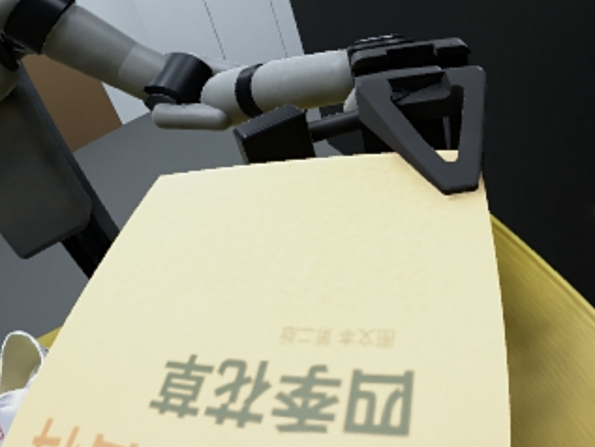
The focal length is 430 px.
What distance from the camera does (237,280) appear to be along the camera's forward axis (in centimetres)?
15.4

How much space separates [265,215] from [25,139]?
1.964 ft

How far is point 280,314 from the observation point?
0.14 metres

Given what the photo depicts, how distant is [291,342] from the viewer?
0.13 metres

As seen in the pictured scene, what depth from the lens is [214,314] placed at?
144 millimetres

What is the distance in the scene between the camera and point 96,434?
0.380 feet

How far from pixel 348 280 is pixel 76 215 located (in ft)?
2.23

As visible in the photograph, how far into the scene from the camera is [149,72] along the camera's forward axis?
496 mm

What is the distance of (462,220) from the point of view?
149mm

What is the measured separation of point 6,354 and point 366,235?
43.3 centimetres

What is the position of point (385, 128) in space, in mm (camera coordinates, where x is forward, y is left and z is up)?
(190, -40, 43)

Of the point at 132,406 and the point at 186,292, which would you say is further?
the point at 186,292

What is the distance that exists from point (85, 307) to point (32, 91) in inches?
30.01

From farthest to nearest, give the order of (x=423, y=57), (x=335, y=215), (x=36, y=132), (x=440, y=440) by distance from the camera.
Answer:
(x=36, y=132) > (x=423, y=57) > (x=335, y=215) > (x=440, y=440)

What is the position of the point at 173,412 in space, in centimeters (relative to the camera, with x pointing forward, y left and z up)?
(11.7, 3.8, -5.6)

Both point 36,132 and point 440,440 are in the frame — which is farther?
point 36,132

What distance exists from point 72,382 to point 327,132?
19.9cm

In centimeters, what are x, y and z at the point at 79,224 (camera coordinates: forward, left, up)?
(69.7, 38.5, 0.5)

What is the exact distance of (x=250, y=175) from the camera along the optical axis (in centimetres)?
20.7

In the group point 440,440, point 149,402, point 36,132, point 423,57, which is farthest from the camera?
point 36,132

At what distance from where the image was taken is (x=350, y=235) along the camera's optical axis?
0.16m

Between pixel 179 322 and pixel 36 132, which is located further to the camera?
pixel 36 132

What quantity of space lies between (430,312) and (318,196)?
7.6 centimetres
